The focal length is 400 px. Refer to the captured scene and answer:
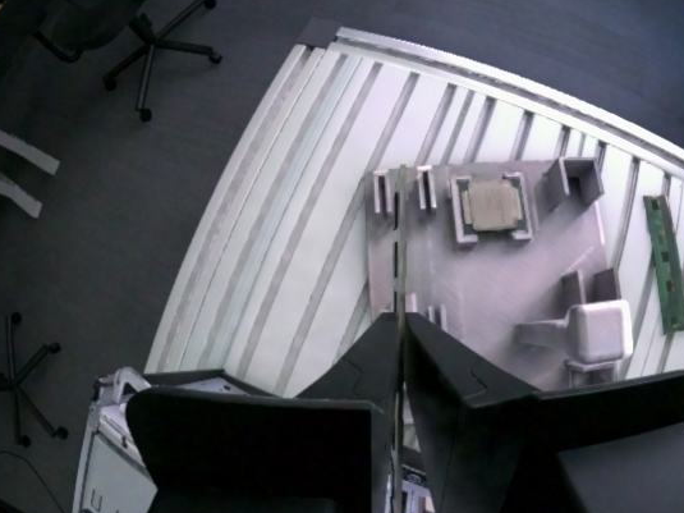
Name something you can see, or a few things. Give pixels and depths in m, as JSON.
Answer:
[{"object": "memory module", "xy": [671, 278], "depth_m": 0.274}, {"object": "cpu", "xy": [505, 213], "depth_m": 0.300}]

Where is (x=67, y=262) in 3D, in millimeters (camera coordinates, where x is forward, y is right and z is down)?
(1441, -1196, 39)

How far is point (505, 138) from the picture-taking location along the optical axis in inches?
13.10

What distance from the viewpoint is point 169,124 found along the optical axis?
55.88 inches

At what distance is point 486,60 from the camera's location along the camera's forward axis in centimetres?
118.9

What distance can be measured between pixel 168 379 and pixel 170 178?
129.0 centimetres

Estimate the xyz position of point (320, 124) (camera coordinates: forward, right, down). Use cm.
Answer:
(37.2, -2.3, -12.8)

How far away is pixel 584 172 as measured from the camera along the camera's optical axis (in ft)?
0.95

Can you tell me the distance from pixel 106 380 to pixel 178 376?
80mm

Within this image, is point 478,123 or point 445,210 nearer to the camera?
point 445,210

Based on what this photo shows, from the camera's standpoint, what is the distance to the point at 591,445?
0.121 ft

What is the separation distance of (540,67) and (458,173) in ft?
3.80

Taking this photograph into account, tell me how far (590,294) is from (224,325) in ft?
1.07

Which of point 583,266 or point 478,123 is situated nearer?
point 583,266

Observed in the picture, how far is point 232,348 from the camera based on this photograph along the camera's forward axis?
35.1cm

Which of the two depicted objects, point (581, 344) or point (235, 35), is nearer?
point (581, 344)

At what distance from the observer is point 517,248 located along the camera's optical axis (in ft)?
1.01

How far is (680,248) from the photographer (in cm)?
27.8
